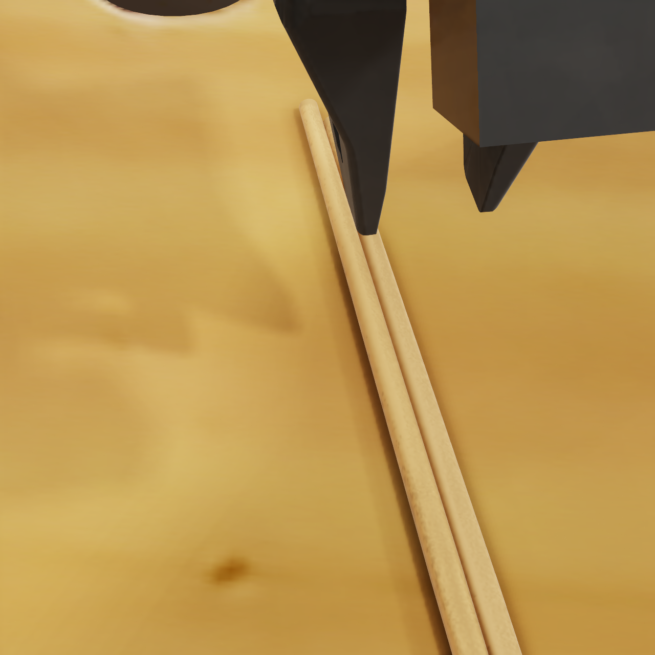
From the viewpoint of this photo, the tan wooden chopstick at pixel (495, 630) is 33.8 cm away.
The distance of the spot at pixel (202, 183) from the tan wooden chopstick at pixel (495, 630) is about 16.5 cm.
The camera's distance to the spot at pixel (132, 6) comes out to 60.1 cm.
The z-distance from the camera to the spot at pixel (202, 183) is 45.2 cm.
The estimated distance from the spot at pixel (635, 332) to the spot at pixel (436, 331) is 4.8 cm.
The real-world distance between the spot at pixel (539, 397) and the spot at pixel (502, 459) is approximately 2.2 cm.
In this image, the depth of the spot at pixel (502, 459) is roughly 38.1 cm.
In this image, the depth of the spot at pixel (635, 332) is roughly 41.2 cm.
